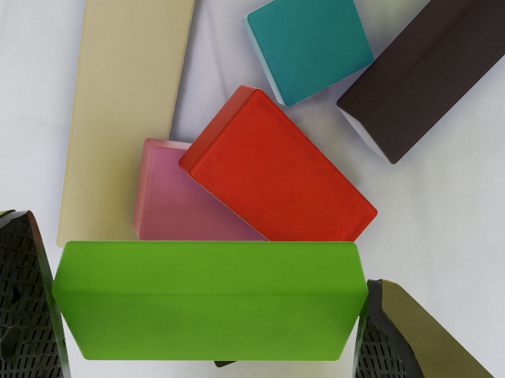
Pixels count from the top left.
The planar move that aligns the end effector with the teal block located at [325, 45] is 33 millimeters right and 45 millimeters up.
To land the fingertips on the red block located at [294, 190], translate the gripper 24 millimeters right, 8 millimeters up and 39 millimeters forward.
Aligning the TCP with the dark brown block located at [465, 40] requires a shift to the right.
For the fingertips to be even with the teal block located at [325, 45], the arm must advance 61 millimeters.
